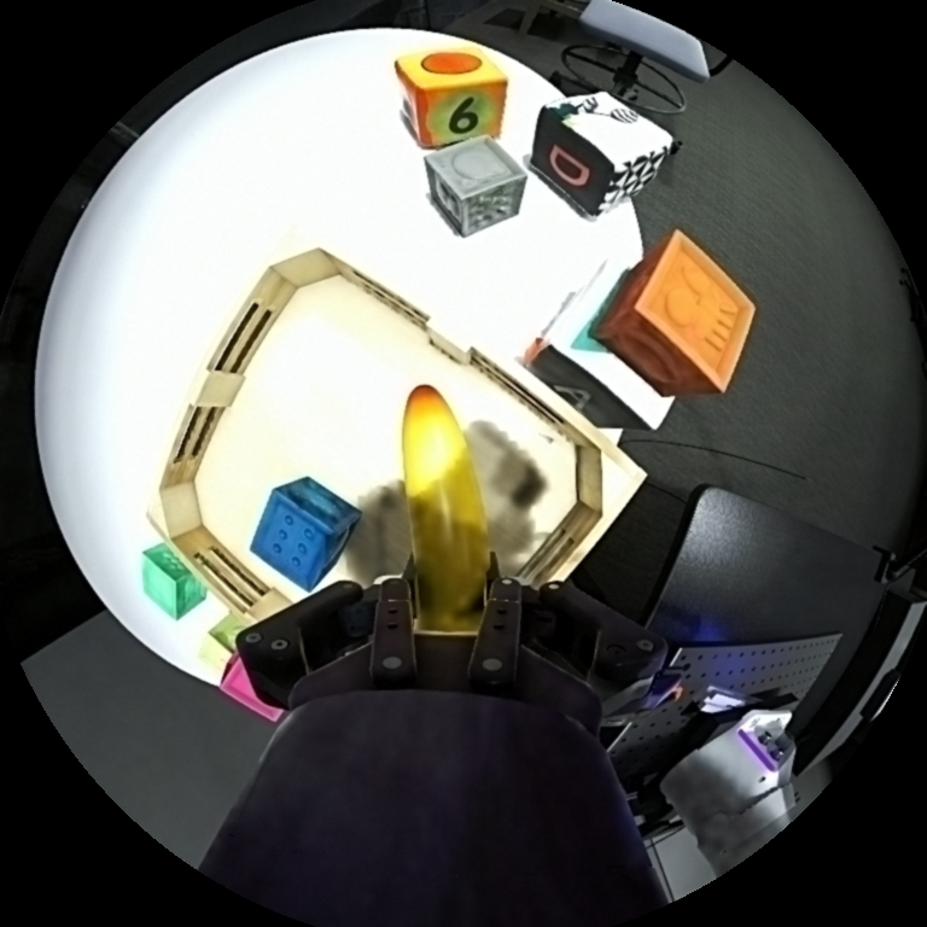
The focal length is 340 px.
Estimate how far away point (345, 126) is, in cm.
20.6
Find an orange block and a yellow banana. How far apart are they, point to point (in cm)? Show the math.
Orange block: pixel (654, 336), depth ≈ 11.9 cm
Yellow banana: pixel (460, 586), depth ≈ 13.8 cm
Gap in the image plane ≈ 13.5 cm
Depth gap = 13.8 - 11.9 = 1.9 cm
Distance = √(gap in the image plane² + depth gap²) = √(13.5² + 1.9²) = 13.6 cm
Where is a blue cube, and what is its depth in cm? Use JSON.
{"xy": [308, 531], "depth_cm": 19.8}
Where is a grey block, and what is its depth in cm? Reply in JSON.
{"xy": [476, 202], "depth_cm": 18.5}
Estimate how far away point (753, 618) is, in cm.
24.4
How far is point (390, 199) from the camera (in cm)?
22.1
